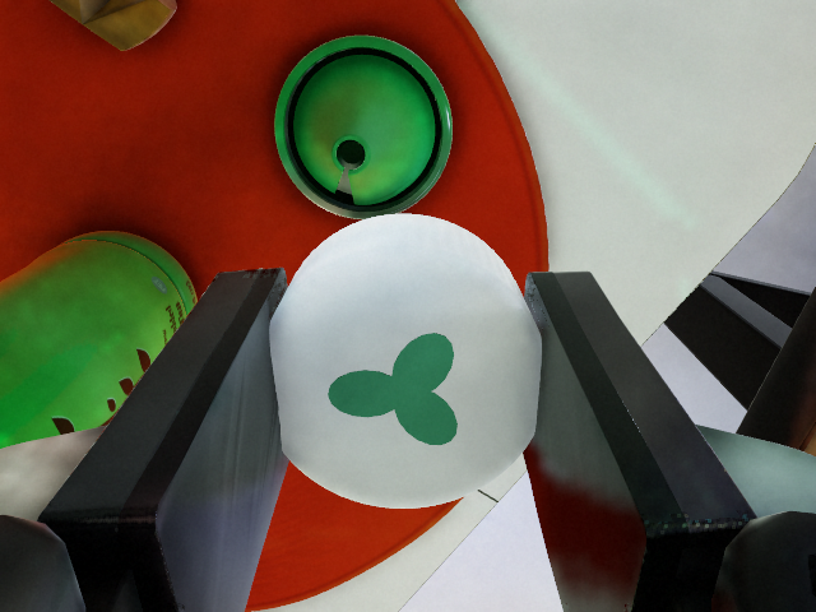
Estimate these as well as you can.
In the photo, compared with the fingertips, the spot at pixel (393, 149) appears higher.
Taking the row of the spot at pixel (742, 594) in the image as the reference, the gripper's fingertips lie above it.
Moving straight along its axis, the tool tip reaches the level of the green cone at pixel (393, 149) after 6 inches.
